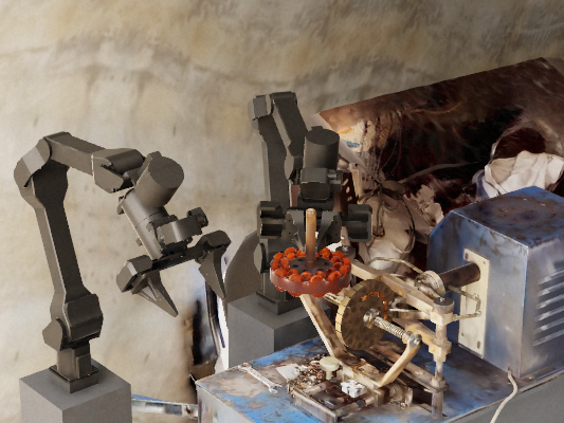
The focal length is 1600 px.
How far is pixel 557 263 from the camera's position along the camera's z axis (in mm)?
2752

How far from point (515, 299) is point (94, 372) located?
738 mm

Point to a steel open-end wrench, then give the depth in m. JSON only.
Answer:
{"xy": [272, 388], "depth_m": 2.748}

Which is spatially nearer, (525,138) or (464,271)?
(464,271)

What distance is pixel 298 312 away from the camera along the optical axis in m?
3.02

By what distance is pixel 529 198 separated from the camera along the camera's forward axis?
287.4 cm

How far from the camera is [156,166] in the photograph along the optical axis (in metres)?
2.39

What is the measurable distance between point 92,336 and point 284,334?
40.5 cm

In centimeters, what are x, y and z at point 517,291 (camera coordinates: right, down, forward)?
(40.5, 13.7, 273.4)

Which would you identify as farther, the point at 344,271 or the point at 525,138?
the point at 525,138

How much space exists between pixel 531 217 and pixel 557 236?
3.28 inches

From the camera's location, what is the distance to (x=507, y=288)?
2.75 m

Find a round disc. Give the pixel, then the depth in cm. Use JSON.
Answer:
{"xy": [351, 325], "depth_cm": 264.1}

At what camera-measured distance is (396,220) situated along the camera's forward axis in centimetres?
361.7

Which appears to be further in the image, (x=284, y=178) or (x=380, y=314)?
(x=284, y=178)

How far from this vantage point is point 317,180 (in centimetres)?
255.2

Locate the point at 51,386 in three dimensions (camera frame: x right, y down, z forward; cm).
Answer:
(-39.9, 30.3, 276.7)

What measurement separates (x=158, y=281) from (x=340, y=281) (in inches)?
11.98

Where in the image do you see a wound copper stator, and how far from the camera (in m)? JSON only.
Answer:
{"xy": [295, 273], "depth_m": 2.512}

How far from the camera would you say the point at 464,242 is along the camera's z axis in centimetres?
281.5
